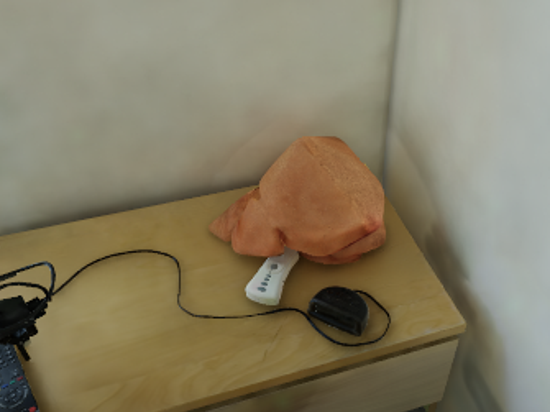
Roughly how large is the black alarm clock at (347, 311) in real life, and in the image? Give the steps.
True size ≈ 9.7 cm
Edge pixels: (315, 295), (367, 321)
Apparent size = √((367 - 315)² + (321 - 295)²) = 58 px
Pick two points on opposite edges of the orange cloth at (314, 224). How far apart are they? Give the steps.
True size ≈ 23.1 cm
Edge pixels: (265, 174), (352, 262)
Apparent size = √((352 - 265)² + (262 - 174)²) = 124 px
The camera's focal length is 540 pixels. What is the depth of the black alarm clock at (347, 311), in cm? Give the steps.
Distance = focal length · true size / apparent size = 540 · 9.7 / 58 = 90.3 cm
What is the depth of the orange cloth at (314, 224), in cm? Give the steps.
Distance = focal length · true size / apparent size = 540 · 23.1 / 124 = 100.6 cm
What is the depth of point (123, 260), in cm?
102.8
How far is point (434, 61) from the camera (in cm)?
97.9
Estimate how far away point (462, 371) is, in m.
1.14
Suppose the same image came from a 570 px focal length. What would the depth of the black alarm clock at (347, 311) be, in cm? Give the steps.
Distance = focal length · true size / apparent size = 570 · 9.7 / 58 = 95.3 cm
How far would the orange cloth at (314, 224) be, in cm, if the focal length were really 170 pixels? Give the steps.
Distance = focal length · true size / apparent size = 170 · 23.1 / 124 = 31.7 cm
